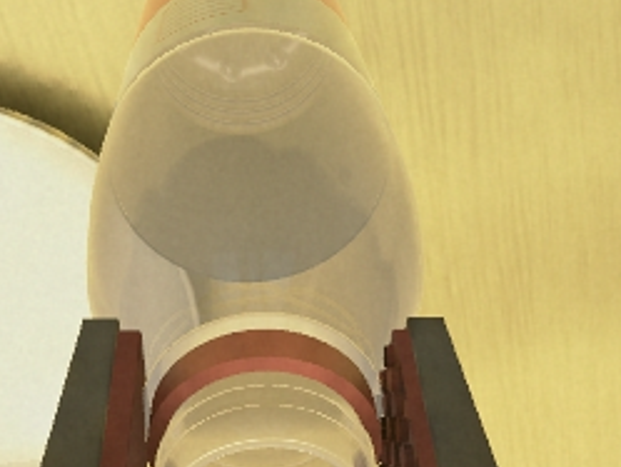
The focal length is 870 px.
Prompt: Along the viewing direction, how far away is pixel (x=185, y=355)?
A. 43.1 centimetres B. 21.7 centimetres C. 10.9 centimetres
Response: C

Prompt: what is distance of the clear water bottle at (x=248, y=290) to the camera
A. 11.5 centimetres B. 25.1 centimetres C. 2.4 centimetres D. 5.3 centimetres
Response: A

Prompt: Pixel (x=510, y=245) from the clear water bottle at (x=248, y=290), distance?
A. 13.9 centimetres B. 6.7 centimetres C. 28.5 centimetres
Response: C

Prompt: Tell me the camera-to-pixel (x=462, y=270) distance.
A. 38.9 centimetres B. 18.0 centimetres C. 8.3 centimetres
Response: A

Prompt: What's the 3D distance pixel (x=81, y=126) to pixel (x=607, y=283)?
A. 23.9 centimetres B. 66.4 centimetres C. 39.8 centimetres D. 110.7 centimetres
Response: A

